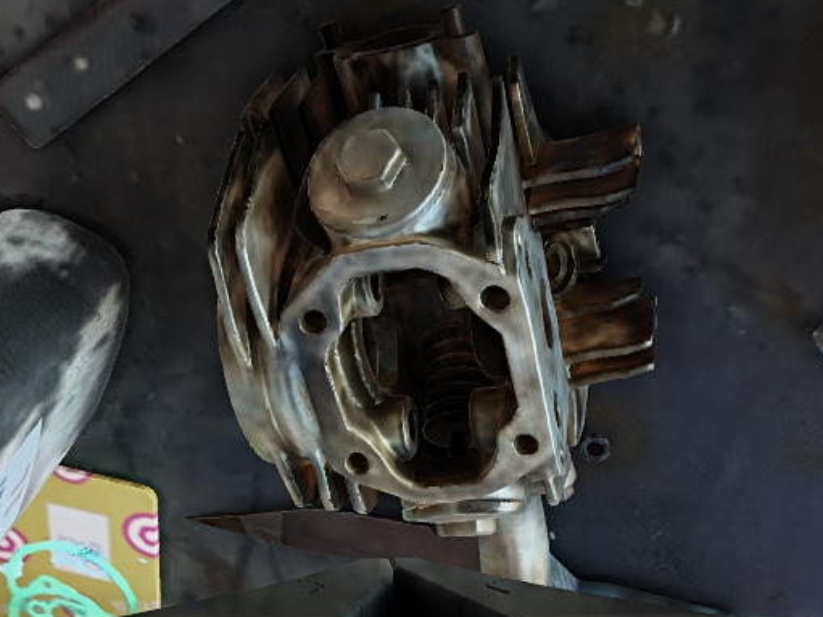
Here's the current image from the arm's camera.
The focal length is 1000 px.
- the flat metal strip in-plane gripper correction (cm): 8.9 left, then 9.4 up
- the surface at (517, 326) in-plane gripper correction (cm): 3.7 right, then 1.9 up
- lateral move to align with the surface at (393, 447) (cm): 0.7 right
